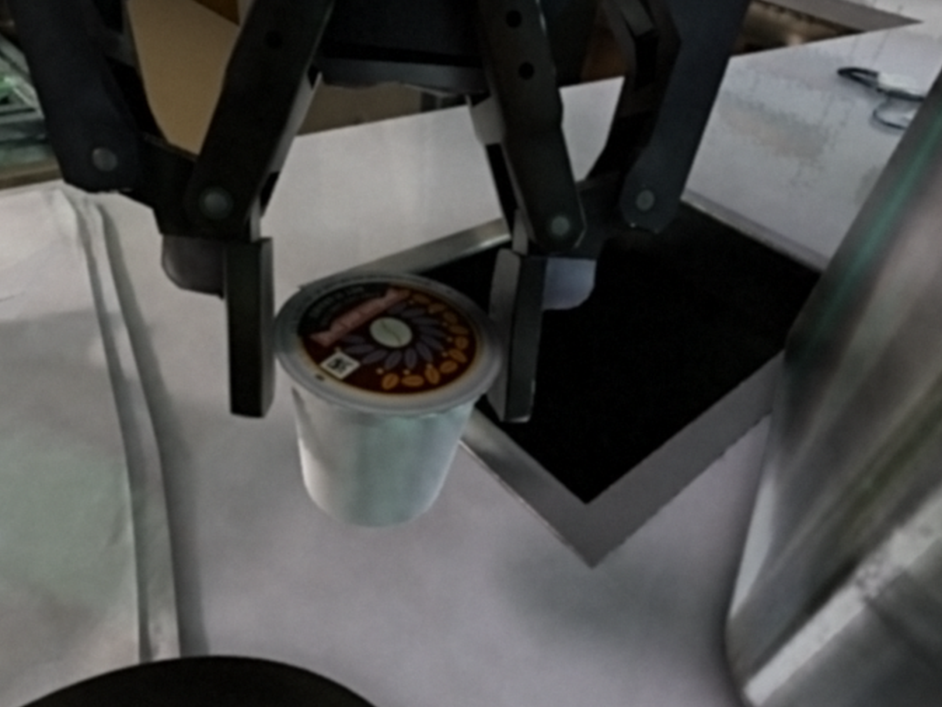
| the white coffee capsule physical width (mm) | 46 |
